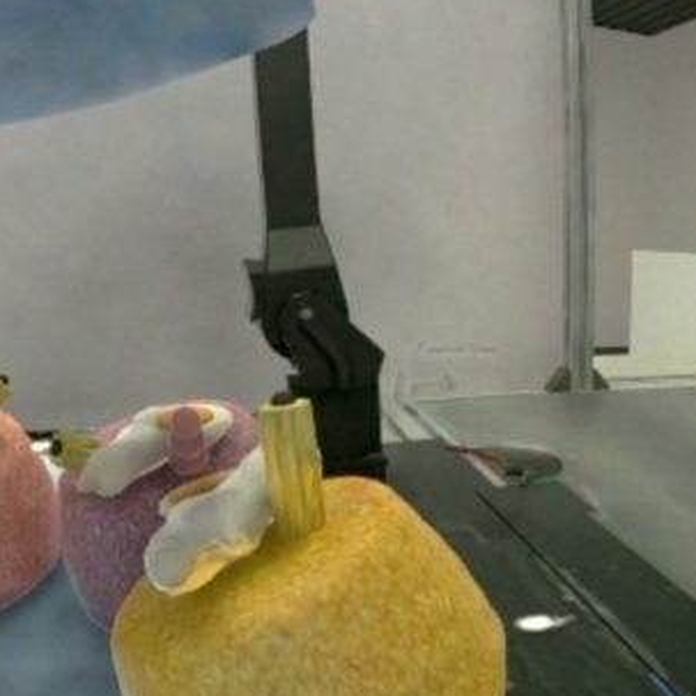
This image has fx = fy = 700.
3D dist the yellow cupcake at pixel (377, 660) to the spot at (504, 274): 74.3 centimetres
the spot at (63, 83) depth from viewpoint: 9.9 centimetres
the yellow cupcake at pixel (377, 660) distance to camera: 6.9 centimetres
depth of the spot at (345, 49): 70.1 centimetres
the spot at (67, 646) camera range: 12.3 centimetres
the spot at (63, 396) to the spot at (67, 646) straight line: 65.9 centimetres
the spot at (504, 274) depth estimate: 78.2 centimetres
